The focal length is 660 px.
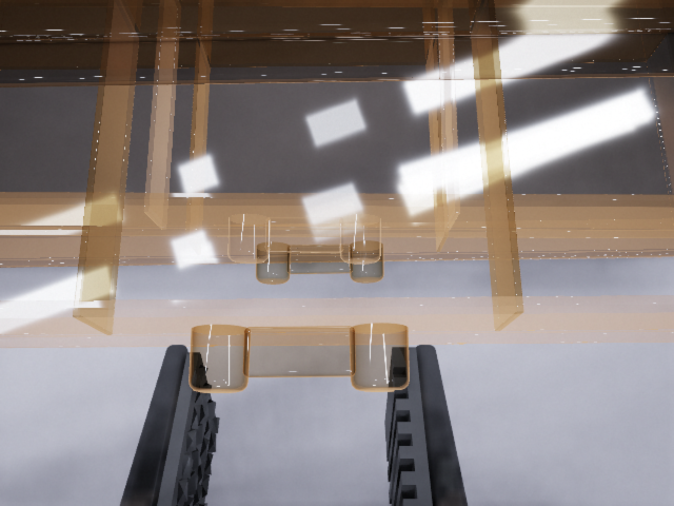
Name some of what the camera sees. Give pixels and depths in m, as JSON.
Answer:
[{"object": "transparent divided box", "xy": [100, 207], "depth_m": 0.115}]

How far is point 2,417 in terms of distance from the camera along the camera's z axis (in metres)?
0.188

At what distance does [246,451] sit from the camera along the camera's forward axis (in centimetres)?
18.5

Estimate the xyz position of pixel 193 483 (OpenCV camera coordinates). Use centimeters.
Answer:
(-2.2, 3.6, 10.2)

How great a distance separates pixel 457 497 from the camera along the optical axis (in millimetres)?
92

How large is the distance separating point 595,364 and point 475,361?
0.114 ft

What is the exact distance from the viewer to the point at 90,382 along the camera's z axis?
0.191 m

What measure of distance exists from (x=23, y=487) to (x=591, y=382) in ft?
0.535

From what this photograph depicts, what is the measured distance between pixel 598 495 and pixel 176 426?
132 millimetres

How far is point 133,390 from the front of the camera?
190mm

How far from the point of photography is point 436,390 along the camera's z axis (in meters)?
0.104

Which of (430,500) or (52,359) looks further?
(52,359)

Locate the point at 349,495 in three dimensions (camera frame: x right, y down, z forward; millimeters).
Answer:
(3, 67, 182)

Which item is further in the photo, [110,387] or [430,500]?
[110,387]

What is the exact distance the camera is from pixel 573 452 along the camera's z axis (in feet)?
0.606

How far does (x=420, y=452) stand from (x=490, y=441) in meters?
0.098

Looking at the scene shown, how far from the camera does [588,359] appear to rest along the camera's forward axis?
19.2 cm
